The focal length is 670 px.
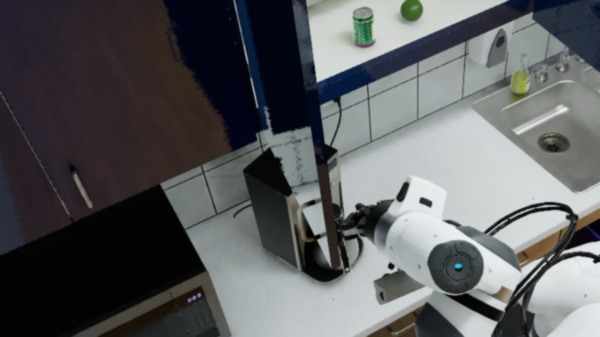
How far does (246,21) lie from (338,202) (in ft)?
2.707

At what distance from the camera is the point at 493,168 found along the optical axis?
2235 millimetres

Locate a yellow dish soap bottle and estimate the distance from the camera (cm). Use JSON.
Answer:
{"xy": [521, 83], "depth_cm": 243.5}

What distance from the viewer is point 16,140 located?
130.7 cm

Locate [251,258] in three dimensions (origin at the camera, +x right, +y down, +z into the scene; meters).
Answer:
(-0.150, 0.282, 2.090)

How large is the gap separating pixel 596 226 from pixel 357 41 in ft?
5.205

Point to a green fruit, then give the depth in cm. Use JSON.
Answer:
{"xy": [413, 13], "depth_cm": 172.2}

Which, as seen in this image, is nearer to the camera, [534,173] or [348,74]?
[348,74]

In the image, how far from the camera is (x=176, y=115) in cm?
145.7

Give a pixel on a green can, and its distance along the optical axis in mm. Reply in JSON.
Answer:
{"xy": [361, 15], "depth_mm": 1651}

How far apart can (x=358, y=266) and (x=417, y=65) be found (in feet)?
2.385

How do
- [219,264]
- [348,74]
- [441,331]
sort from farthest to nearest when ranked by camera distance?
[219,264] → [348,74] → [441,331]

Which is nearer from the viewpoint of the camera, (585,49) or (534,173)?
(585,49)

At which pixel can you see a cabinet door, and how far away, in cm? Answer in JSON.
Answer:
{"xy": [283, 108], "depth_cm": 123.8}

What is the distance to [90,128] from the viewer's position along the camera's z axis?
137.3cm

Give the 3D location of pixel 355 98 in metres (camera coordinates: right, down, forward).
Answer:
(0.183, -0.232, 2.219)

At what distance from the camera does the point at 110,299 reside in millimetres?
1642

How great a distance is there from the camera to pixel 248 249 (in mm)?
2118

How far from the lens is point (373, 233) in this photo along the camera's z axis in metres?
1.009

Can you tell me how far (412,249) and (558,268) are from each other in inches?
24.88

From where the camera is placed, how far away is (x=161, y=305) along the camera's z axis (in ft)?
5.467
